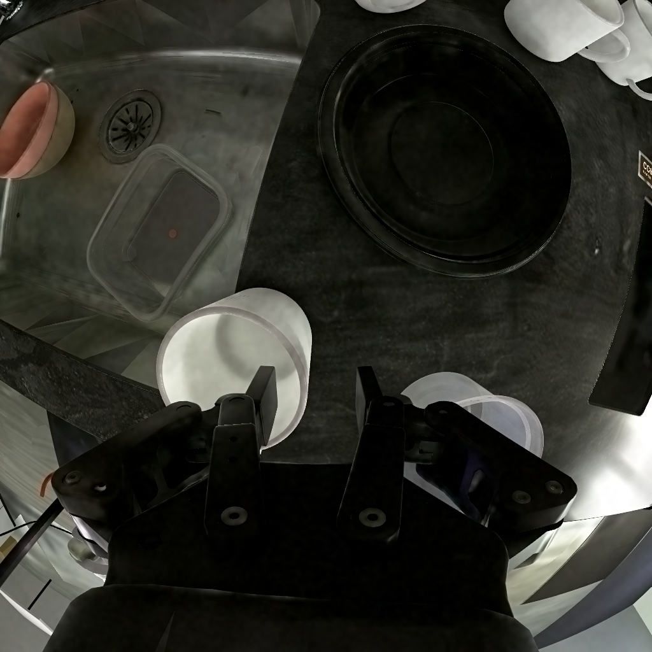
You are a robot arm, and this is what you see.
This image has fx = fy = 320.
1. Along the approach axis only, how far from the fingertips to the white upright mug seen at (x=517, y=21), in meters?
Approximately 0.058 meters
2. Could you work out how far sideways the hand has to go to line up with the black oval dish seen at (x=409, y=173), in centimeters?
Right by 6.3 centimeters
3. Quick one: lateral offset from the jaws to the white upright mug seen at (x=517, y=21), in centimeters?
Right by 16.6 centimeters
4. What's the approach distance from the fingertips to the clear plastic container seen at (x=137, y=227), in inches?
Approximately 9.2 inches
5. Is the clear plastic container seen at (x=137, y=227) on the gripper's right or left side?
Left
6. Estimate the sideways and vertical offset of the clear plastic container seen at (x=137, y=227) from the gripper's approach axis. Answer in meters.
Left by 0.243 meters, then up by 0.105 meters
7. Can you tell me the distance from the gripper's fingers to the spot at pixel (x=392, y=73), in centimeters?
Approximately 21.8 centimeters
